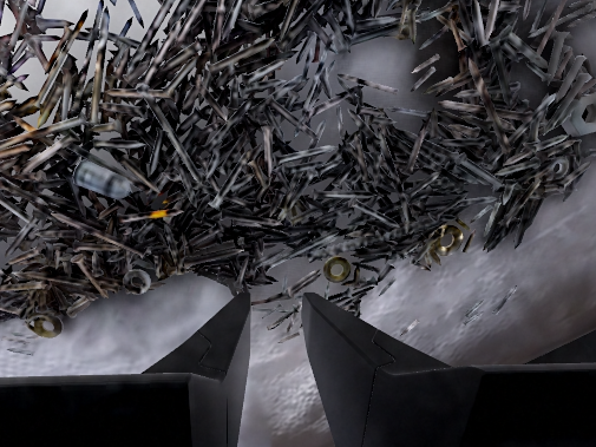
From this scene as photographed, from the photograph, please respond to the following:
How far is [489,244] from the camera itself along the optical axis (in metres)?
0.150

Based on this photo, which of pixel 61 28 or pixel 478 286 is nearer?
pixel 61 28

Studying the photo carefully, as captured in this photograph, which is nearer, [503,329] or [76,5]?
[76,5]

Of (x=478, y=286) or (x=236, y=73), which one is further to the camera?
(x=478, y=286)

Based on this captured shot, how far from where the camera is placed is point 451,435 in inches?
1.55

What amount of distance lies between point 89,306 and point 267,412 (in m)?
0.106

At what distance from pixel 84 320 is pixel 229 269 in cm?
7.4

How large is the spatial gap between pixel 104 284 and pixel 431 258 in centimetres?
15.0

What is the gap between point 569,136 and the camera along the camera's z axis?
0.146m

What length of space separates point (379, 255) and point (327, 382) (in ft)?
0.244

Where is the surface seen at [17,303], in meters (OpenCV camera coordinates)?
(-0.122, 0.035, 0.119)

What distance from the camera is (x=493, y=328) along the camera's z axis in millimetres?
165

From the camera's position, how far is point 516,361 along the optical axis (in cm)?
17.2

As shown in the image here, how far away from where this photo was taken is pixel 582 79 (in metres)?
0.138

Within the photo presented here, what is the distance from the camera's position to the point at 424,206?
0.130 metres

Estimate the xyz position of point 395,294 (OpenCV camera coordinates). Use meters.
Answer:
(0.048, 0.036, 0.153)

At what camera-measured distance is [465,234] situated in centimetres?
15.2
